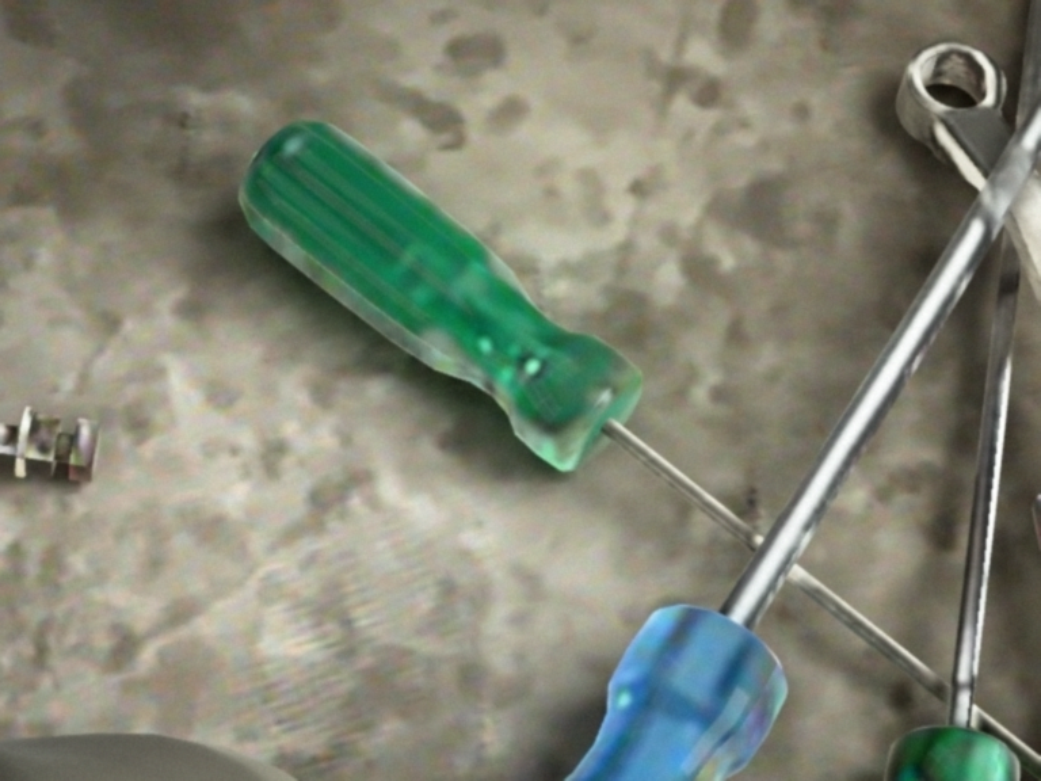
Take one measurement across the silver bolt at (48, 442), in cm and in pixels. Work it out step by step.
Physical span: about 1.2 cm
Edge pixels: (46, 475), (51, 415)
Apparent span = sqrt((51 - 46)^2 + (475 - 415)^2) = 60 px
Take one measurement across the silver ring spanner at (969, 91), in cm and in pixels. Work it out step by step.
Physical span: about 2.5 cm
Edge pixels: (928, 147), (994, 59)
Apparent span = sqrt((994 - 928)^2 + (147 - 59)^2) = 110 px
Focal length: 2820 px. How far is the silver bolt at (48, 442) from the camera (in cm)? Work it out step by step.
Depth = focal length * physical span / apparent span = 2820 * 1.2 / 60 = 56.4 cm
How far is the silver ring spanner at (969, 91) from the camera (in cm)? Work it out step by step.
Depth = focal length * physical span / apparent span = 2820 * 2.5 / 110 = 64.1 cm
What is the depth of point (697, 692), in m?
0.52
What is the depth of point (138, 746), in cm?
32.8
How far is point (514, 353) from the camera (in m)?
0.57
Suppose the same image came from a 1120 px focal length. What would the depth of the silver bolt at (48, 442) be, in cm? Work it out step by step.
Depth = focal length * physical span / apparent span = 1120 * 1.2 / 60 = 22.4 cm
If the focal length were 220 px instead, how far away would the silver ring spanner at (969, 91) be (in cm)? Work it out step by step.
Depth = focal length * physical span / apparent span = 220 * 2.5 / 110 = 5.0 cm
